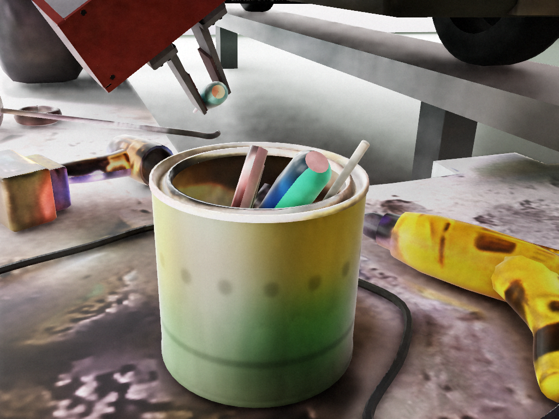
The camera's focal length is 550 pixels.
(1) Estimate depth: the teal handled screwdriver near [220, 91]. (Unit: cm) Tell me briefly.
Solution: That's 51.2 cm.
(2) If you measured straight from the slide hammer near [16, 113] to the black power cord near [404, 343] with a ruler, what would you get? (Unit: cm) Tell me briefly.
Solution: About 87.6 cm, straight-line.
(3) Estimate how far from the lens the black power cord near [404, 343] is. (Unit: cm) Tell me briefly.
Solution: 46.2 cm from the camera.
(4) Which object lies further away from the lens, point [231, 388] or the slide hammer near [16, 113]? Tell me briefly.
Solution: The more distant is the slide hammer near [16, 113].
(5) Would you say point [209, 149] sits under 98 cm away from the camera?
Solution: Yep.
